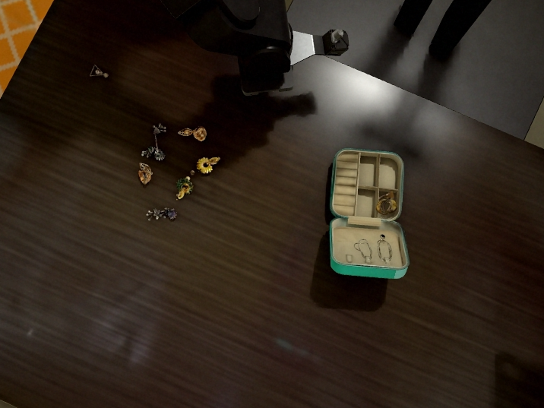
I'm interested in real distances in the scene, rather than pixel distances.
Query: how far between point <276, 58> and point <286, 75>
Roughly is fine. Reply in plain English.
Result: ~7 centimetres
Query: Point <309, 41> — depth? Roughly is fine. Reply in plain English.
Result: 81 centimetres.
Query: For point <456, 60> and point <276, 58>, which is farther from the camera? Reply in plain English.
Result: That would be point <456, 60>.
Query: Quick one: point <194, 9> nearer the lens than point <286, 75>?
Result: yes
Query: Estimate how far from the lens point <183, 129> is. Roughly is fine. Reply in plain English.
Result: About 92 centimetres from the camera.
Query: Estimate the camera's range to point <203, 136>. Roughly is fine. Reply in plain English.
Result: It's roughly 92 centimetres from the lens.
